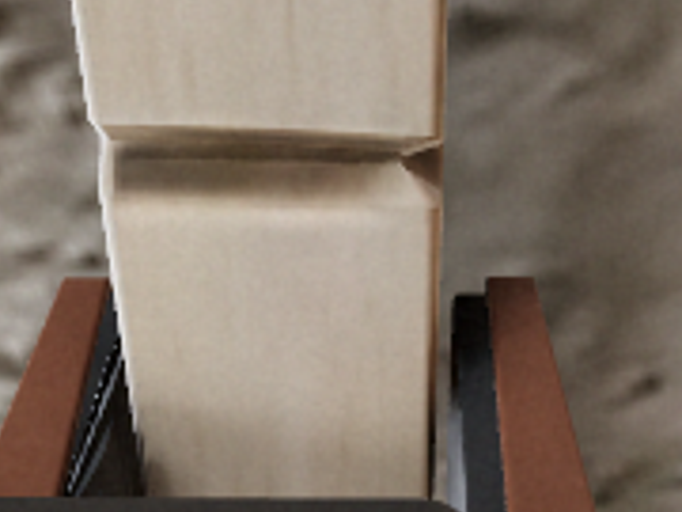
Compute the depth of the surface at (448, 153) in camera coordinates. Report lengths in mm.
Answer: 152
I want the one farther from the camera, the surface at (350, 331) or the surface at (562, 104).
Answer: surface at (562, 104)
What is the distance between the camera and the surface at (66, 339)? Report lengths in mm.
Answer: 122
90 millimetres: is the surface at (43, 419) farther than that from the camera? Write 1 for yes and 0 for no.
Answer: 1
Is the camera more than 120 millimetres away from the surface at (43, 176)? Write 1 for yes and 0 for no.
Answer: 1
